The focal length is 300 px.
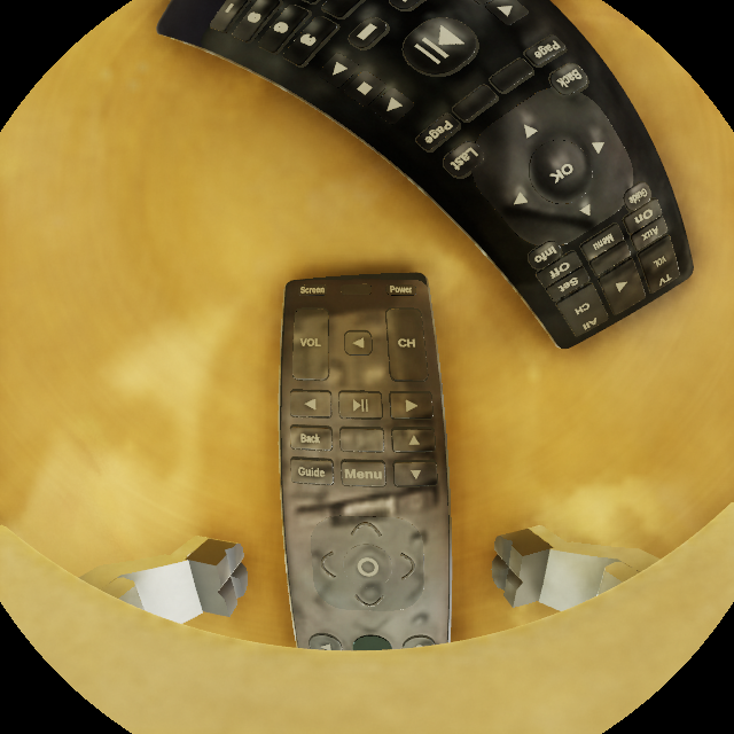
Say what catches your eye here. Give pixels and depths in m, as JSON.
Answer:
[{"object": "black remote control", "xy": [596, 210], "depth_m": 0.050}, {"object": "dark remote control", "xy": [340, 421], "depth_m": 0.079}]

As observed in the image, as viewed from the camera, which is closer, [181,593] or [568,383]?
[181,593]

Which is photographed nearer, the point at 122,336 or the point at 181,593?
the point at 181,593

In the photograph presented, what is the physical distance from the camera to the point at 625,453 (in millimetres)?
76

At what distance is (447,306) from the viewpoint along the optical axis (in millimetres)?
104

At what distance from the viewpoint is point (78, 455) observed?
0.224 ft

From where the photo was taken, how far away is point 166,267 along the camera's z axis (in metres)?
0.088

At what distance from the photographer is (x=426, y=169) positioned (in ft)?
0.180

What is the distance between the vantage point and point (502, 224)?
60mm

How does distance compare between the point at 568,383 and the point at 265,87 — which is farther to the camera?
the point at 568,383

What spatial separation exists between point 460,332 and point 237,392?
8.9 centimetres

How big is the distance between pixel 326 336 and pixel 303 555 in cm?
6.2

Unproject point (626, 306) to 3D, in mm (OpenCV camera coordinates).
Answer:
(77, -18, 65)

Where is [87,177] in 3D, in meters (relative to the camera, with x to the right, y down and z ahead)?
(-0.092, -0.063, 0.053)

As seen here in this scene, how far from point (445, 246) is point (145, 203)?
0.347 ft

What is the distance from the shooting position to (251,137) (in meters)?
0.069

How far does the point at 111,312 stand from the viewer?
8.0 centimetres

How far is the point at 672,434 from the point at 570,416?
4.2 cm
